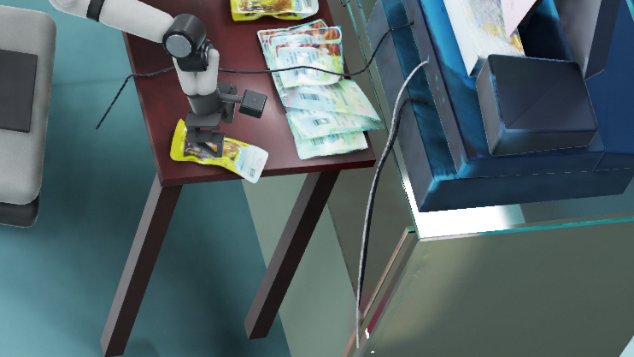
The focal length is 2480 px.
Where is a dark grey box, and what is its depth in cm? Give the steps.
Pixel: (558, 99)
Opposite edges: (480, 106), (588, 94)
Size in the image = sqrt((588 - 480)**2 + (106 - 94)**2) = 109 px
Real size ~ 19.5 cm
Depth = focal length * real size / size in the image = 2480 * 19.5 / 109 = 443.7 cm
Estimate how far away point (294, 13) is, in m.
4.754
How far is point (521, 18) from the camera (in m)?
4.295
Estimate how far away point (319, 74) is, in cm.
466.8
